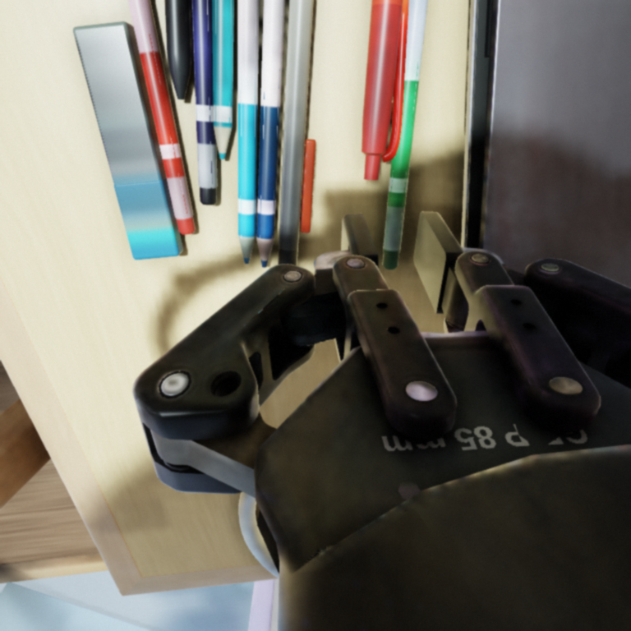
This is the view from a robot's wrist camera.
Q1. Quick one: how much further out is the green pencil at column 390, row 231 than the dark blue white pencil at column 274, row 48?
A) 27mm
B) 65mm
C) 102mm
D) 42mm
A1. A

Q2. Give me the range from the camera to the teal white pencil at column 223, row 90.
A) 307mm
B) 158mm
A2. B

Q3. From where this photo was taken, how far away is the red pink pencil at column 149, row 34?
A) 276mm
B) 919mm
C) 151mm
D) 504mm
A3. C

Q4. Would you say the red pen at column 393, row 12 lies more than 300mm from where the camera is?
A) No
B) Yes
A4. A

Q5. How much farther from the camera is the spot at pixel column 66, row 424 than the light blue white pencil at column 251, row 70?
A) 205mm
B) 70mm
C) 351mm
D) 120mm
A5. B

